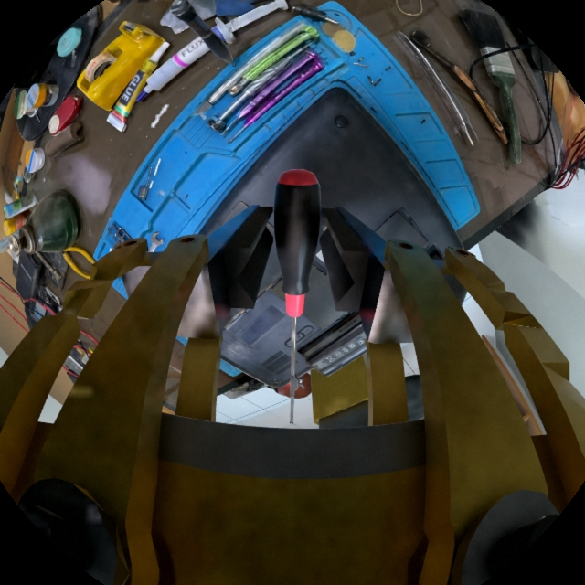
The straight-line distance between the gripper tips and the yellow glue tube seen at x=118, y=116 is 9.9 inches.
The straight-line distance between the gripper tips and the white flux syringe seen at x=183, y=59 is 8.3 inches.
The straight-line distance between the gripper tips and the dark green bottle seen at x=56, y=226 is 12.2 inches.
